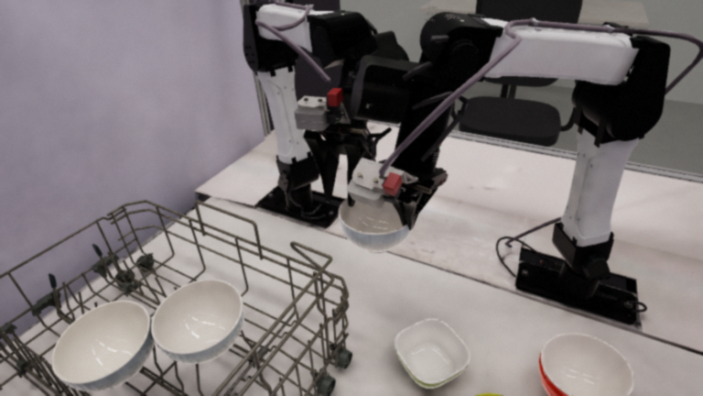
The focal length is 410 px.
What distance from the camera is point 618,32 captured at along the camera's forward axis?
1.593 feet

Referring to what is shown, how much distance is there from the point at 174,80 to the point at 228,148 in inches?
10.25

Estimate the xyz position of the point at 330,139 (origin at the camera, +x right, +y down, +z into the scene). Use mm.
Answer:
(-31, -87, 613)

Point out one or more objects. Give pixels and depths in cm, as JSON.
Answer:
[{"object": "grey dish rack", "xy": [323, 383], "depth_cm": 60.4}, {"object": "white square bowl", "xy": [437, 354], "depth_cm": 66.8}, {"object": "red-white bowl", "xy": [572, 372], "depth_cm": 61.2}, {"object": "white round bowl", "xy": [124, 349], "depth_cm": 57.7}]

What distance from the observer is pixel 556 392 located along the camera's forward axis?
0.55 meters

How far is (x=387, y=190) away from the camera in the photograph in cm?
43.4

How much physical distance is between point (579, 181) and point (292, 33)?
1.670ft

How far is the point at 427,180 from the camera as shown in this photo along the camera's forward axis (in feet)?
1.61

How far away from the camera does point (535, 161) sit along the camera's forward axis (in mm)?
1141

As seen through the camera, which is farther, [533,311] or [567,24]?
[533,311]

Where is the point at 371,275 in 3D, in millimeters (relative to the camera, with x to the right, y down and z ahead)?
(40, 155, 823)

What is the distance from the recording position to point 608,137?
0.54 m

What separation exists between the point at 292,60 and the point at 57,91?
1.401ft

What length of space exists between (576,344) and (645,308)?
7.17 inches

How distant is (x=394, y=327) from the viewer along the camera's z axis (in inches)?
28.32

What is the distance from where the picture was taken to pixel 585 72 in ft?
1.60

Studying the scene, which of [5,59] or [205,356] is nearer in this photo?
[205,356]

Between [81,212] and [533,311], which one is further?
[81,212]
